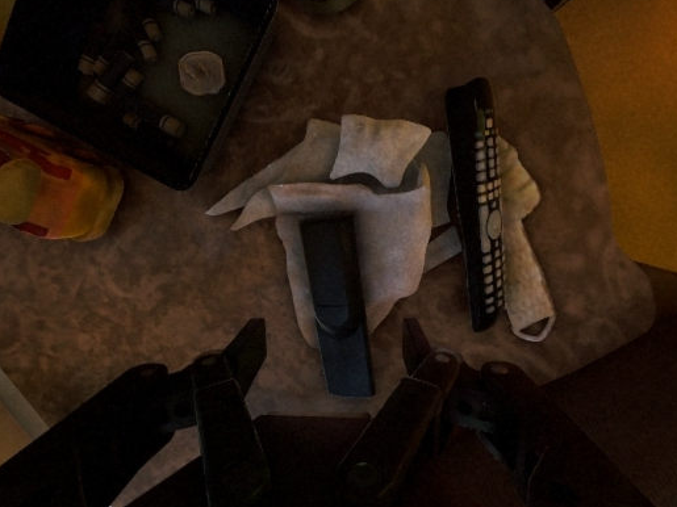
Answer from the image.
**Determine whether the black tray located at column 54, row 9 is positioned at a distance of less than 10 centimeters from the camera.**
No

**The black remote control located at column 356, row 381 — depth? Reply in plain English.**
Its depth is about 31.5 centimeters.

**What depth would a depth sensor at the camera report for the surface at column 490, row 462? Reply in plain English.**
I'd say 29.2 centimeters.

